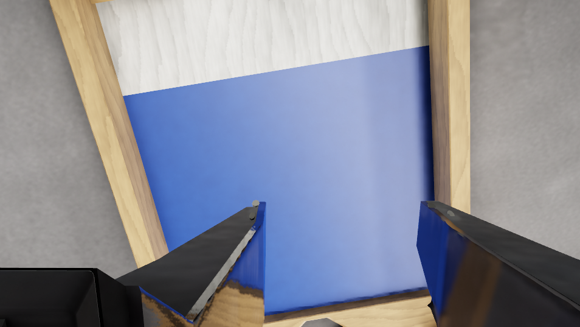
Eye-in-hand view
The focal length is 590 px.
(1) Compare the depth of the spot at pixel 104,42 and the spot at pixel 431,163. Which is farther?
(a) the spot at pixel 431,163 (b) the spot at pixel 104,42
Solution: a
(2) Quick one: the spot at pixel 58,47 or the spot at pixel 525,201, which is farther out from the camera?
(a) the spot at pixel 525,201 (b) the spot at pixel 58,47
Solution: a
(3) Between the spot at pixel 349,81 and the spot at pixel 58,47, what's the distance?
(a) 3 in (b) 6 in (c) 2 in (d) 1 in
Solution: a
(4) How far away does the spot at pixel 540,200 sit from the point where this was shot?
(a) 69 in (b) 8 in (c) 17 in (d) 34 in
Solution: b
(5) How far is the spot at pixel 348,120 from the spot at pixel 104,42?
(a) 3 in (b) 6 in
Solution: a
